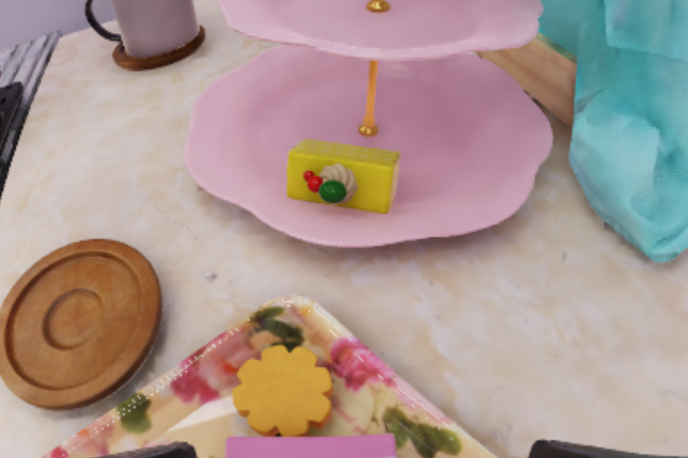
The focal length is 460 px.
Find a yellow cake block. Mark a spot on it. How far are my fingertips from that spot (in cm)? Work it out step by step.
Where the fingertips would meet: pixel (362, 447), depth ≈ 9.9 cm
Yellow cake block: pixel (312, 179), depth ≈ 25.2 cm
Ahead = object depth - fingertip depth = 25.2 - 9.9 = 15.3 cm
Right of the fingertips ≈ -2.6 cm
Down from the fingertips ≈ -7.4 cm
Straight-line distance = sqrt(ahead^2 + right^2 + down^2) = sqrt(15.3^2 + (-2.6)^2 + (-7.4)^2) = 17.2 cm
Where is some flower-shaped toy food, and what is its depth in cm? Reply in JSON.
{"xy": [302, 401], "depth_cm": 18.4}
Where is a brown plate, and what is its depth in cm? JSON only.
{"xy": [90, 289], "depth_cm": 22.8}
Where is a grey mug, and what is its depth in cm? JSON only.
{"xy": [163, 4], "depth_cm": 39.4}
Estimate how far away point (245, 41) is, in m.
0.469
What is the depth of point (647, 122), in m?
0.261
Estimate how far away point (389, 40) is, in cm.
23.7
